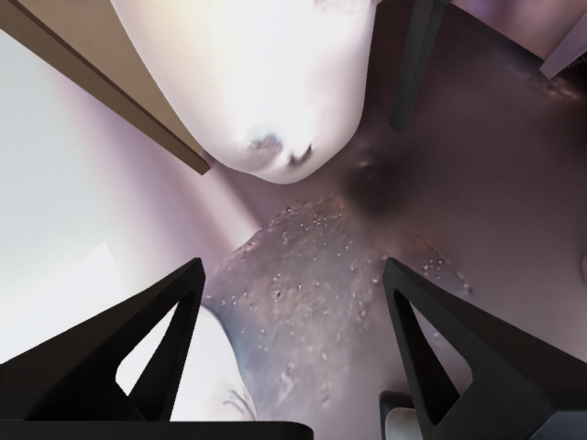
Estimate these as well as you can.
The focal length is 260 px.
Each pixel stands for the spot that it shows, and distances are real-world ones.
Question: How far would I have to move to get from pixel 524,349 to pixel 70,404 in a straight line?
Answer: around 4.1 inches

Question: what depth is pixel 107,87 at
Answer: around 24.4 inches

Question: How far away from the viewer does pixel 140,348 sit?
Answer: around 26.7 inches

Question: what is distance between pixel 140,348 and pixel 209,360
Answer: around 7.2 inches

Question: Pixel 70,404 or pixel 209,360: which one is nearer the camera?
Answer: pixel 70,404

Question: Of the two, pixel 524,349 and pixel 238,41, which one is farther back?
Answer: pixel 238,41

